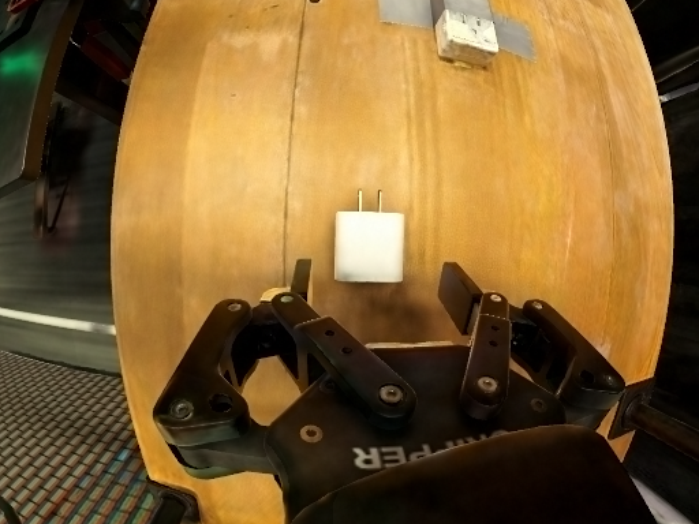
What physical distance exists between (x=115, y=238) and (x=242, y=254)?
109 mm

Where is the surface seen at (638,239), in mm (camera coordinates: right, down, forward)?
(312, -31, 237)

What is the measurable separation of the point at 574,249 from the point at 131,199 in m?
0.365

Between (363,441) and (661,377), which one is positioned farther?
(661,377)

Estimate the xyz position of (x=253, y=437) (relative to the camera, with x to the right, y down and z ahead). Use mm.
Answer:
(-24, 43, 66)

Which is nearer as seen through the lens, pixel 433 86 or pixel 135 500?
pixel 433 86

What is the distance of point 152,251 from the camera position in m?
0.198

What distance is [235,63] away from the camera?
0.195 m

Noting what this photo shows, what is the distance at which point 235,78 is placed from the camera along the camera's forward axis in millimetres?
196

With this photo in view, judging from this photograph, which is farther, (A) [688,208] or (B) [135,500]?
(B) [135,500]

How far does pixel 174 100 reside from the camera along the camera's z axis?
0.631ft

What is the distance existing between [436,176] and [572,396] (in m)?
0.174

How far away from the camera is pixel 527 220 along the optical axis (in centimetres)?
22.2

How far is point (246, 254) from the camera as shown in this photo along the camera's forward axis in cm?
20.5

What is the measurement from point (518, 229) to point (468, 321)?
132 mm

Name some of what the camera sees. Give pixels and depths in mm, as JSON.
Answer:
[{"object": "duct tape", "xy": [418, 14], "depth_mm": 203}, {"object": "white charger block", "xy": [359, 254], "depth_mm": 184}]

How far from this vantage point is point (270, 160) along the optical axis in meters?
0.203

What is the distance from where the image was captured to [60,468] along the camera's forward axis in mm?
349
